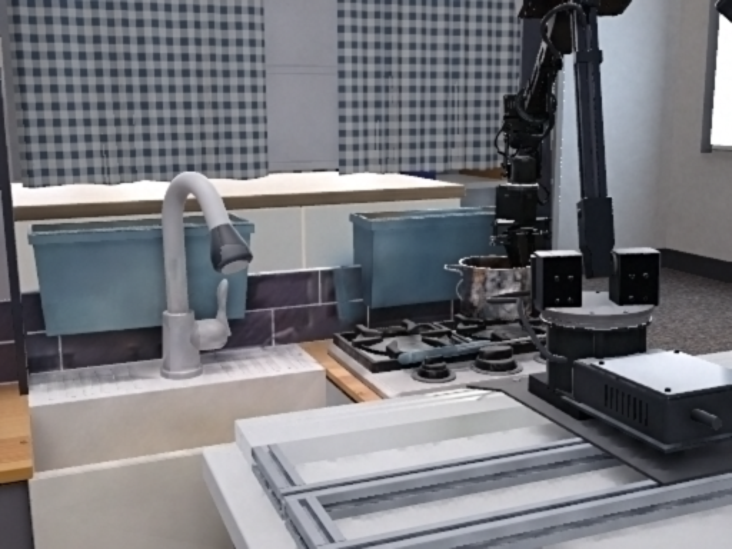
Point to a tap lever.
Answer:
(208, 333)

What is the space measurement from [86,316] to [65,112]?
22.8cm

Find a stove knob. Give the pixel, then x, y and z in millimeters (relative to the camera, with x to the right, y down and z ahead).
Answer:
(426, 369), at (65, 102, 907)

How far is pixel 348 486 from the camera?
1.946 feet

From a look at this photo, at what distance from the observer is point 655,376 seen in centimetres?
64.0

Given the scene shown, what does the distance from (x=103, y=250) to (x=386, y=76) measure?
0.411m

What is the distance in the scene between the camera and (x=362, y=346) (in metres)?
0.985

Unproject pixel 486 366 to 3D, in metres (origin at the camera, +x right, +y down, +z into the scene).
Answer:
(0.133, 0.102, 0.929)

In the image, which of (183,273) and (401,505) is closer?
(401,505)

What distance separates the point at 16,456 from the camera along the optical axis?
29.33 inches

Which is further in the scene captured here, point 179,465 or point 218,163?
point 218,163

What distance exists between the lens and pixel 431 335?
1.023m

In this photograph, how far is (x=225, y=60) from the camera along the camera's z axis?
3.246 feet

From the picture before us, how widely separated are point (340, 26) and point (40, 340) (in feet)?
1.695

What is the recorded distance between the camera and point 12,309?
2.902 feet

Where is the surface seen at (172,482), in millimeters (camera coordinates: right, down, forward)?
(-179, 192, 777)

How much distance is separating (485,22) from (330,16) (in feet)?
0.691

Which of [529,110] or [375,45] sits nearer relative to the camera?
[529,110]

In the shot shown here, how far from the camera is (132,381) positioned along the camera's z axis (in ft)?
3.113

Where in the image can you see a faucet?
(223, 242)
